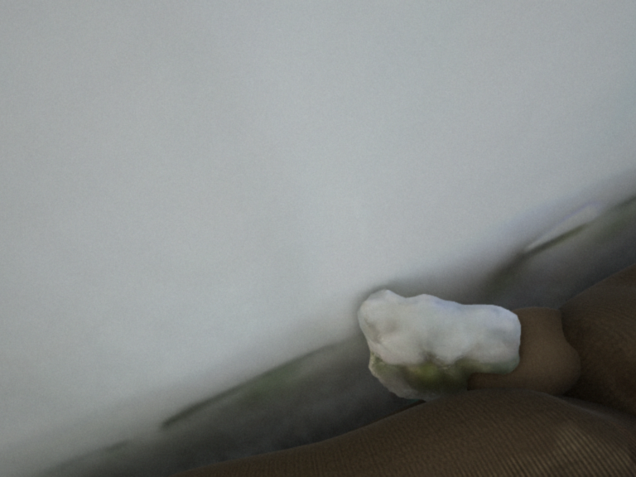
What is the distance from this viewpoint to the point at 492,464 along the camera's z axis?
0.800 feet

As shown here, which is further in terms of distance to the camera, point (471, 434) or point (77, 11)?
point (471, 434)

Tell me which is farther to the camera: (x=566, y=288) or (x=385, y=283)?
(x=566, y=288)

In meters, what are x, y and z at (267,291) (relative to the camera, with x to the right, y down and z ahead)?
(-0.060, 0.059, 0.323)

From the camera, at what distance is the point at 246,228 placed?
27.3cm

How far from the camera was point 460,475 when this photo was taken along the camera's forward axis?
9.59 inches

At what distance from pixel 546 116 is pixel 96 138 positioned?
0.426 meters

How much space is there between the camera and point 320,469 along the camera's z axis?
26.5 cm

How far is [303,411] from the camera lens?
491 millimetres

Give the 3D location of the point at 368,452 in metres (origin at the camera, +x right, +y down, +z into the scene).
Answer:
(0.042, 0.192, 0.271)

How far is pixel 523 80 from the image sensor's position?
30.7cm

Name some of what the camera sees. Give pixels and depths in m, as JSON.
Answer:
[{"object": "white cloth", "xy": [456, 341], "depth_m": 0.313}]

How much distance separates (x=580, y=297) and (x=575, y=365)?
0.080 metres

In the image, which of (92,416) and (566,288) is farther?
(566,288)

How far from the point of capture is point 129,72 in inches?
7.12

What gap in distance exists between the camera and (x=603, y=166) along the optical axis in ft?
1.410

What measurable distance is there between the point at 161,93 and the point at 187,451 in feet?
1.629

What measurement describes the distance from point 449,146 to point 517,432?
0.835 ft
